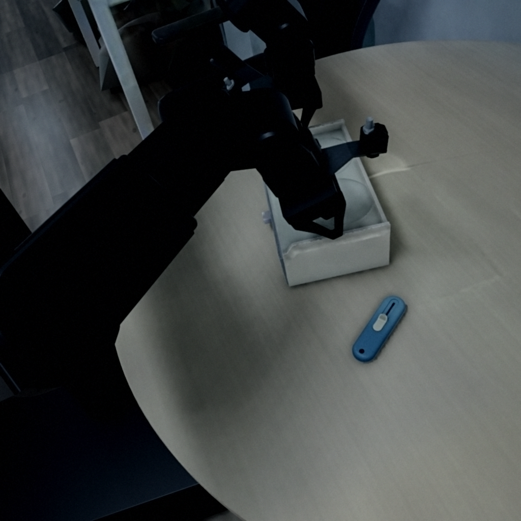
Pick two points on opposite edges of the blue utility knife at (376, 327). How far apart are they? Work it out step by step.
Physical size ≈ 3.0 cm
Edge pixels: (368, 322), (388, 335)
Size in pixels = √((388 - 368)² + (335 - 322)²) = 24 px
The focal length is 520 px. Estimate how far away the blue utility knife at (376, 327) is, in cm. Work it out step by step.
Depth = focal length · physical size / size in pixels = 520 · 3.0 / 24 = 65.0 cm
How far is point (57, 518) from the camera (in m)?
1.072
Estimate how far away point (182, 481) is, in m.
1.082
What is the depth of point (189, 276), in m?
0.784
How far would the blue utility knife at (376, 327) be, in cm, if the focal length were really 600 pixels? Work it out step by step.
Depth = focal length · physical size / size in pixels = 600 · 3.0 / 24 = 75.0 cm
